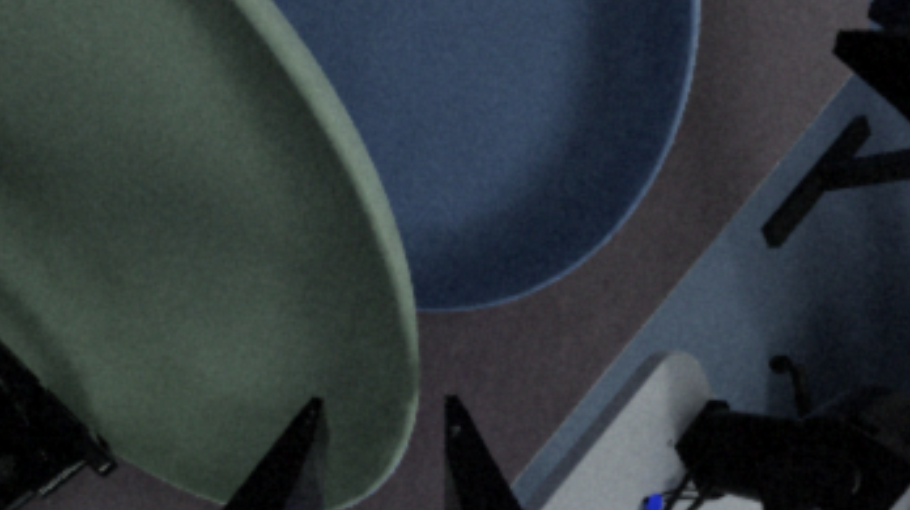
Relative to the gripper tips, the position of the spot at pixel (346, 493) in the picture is lower.
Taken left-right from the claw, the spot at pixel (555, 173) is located 6cm to the right.
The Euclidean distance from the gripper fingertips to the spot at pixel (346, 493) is 6cm.
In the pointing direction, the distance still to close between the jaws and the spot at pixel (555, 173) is 13cm.
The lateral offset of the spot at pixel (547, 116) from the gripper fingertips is 5cm to the right.
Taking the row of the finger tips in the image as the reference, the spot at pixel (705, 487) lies below it.
